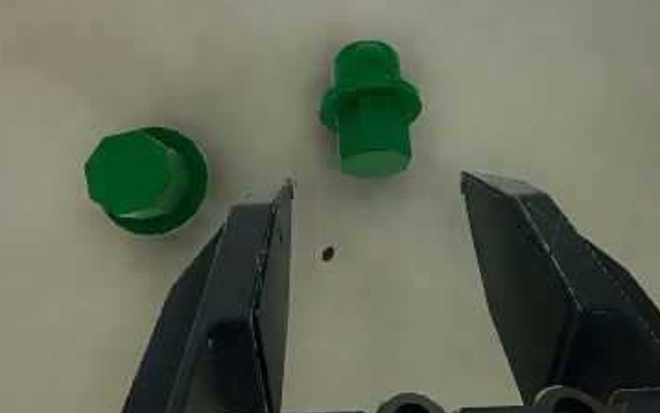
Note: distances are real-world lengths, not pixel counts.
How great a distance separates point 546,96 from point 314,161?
69 millimetres

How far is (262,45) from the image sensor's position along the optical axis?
13.3 centimetres

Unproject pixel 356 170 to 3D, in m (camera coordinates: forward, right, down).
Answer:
(0.116, 0.007, -0.009)

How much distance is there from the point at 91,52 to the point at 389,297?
0.354 feet

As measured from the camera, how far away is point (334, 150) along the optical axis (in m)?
0.131

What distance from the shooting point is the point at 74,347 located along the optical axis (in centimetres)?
12.8

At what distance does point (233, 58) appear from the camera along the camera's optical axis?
0.133 metres

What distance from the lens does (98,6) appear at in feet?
0.439

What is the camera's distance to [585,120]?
0.431 ft

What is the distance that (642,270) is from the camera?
0.129 meters

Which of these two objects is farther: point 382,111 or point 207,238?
point 207,238

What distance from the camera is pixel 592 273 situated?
62mm

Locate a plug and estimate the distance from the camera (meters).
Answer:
(380, 102), 0.109 meters

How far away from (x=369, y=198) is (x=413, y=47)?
46 millimetres

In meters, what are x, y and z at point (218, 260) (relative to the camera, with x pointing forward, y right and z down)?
(0.068, -0.016, 0.007)

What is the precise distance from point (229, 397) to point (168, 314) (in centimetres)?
1.4

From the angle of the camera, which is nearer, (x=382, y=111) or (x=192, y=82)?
(x=382, y=111)

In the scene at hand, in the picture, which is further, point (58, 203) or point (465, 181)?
point (58, 203)
